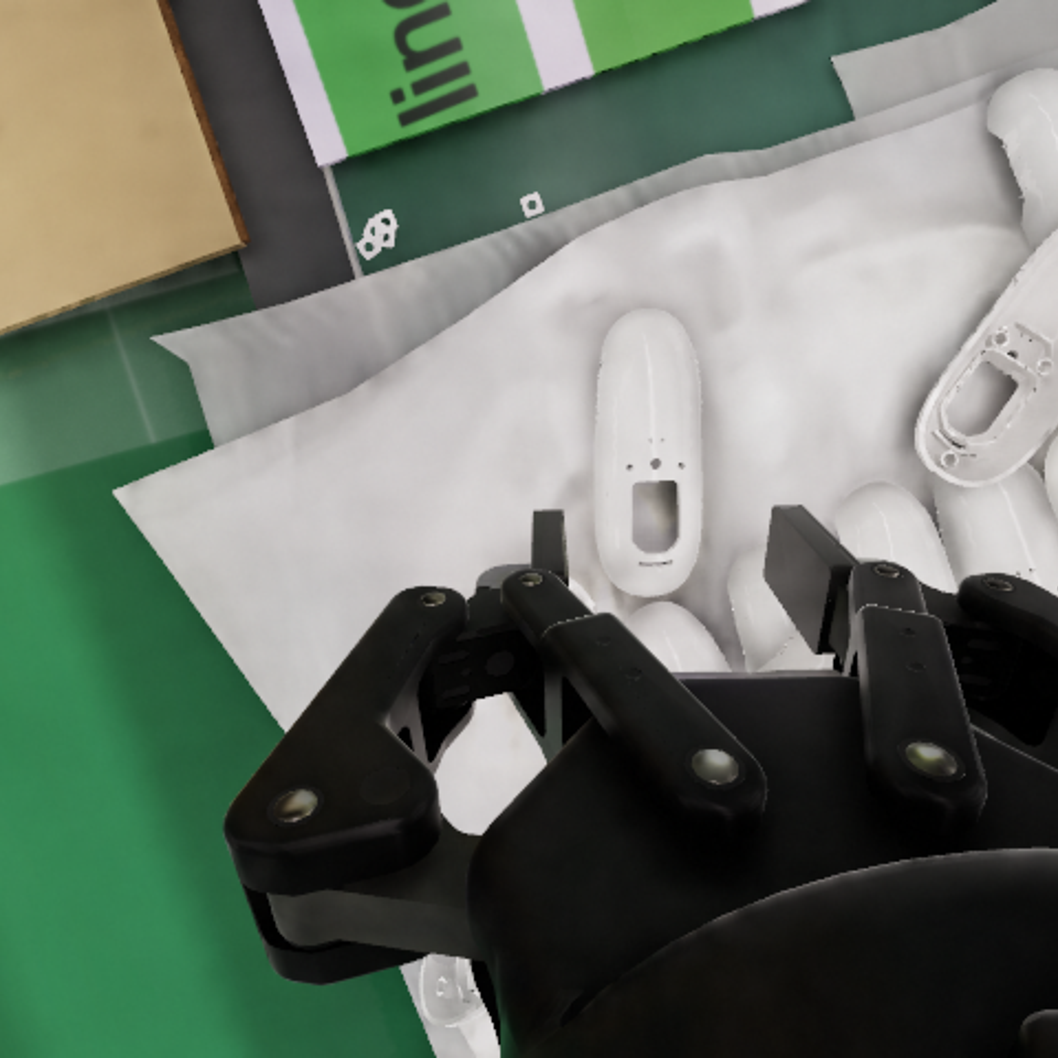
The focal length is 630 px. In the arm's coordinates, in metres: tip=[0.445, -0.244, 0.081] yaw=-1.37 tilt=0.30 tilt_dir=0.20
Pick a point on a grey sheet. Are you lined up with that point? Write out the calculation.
Grey sheet: pixel (940, 56)
Spot straight below the gripper: (634, 514)
Offset right in the picture ≈ 0.106 m
Offset up in the picture ≈ 0.157 m
Picture right, in the arm's axes = (cos(yaw), sin(yaw)) = (cos(-1.37), sin(-1.37)) = (0.199, -0.980)
Picture up, in the arm's axes = (-sin(yaw), cos(yaw)) = (0.980, 0.199)
Move = offset right × picture right + offset up × picture up = 0.106 × (0.199, -0.980) + 0.157 × (0.980, 0.199) = (0.175, -0.073) m
Target = tip + move = (0.445, -0.244) + (0.175, -0.073) = (0.620, -0.317) m
Distance to move = √(0.175² + (-0.073)²) = 0.190 m
Lined up (within 0.02 m)? 0.190 ≥ 0.02, so no
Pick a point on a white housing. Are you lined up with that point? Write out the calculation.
White housing: pixel (646, 382)
Spot straight below the gripper: (634, 514)
Offset right in the picture ≈ 0.001 m
Offset up in the picture ≈ 0.045 m
Picture right, in the arm's axes = (cos(yaw), sin(yaw)) = (cos(-1.37), sin(-1.37)) = (0.199, -0.980)
Picture up, in the arm's axes = (-sin(yaw), cos(yaw)) = (0.980, 0.199)
Move = offset right × picture right + offset up × picture up = 0.001 × (0.199, -0.980) + 0.045 × (0.980, 0.199) = (0.044, 0.008) m
Target = tip + move = (0.445, -0.244) + (0.044, 0.008) = (0.489, -0.236) m
Distance to move = √(0.044² + 0.008²) = 0.045 m
Lined up (within 0.02 m)? 0.045 ≥ 0.02, so no
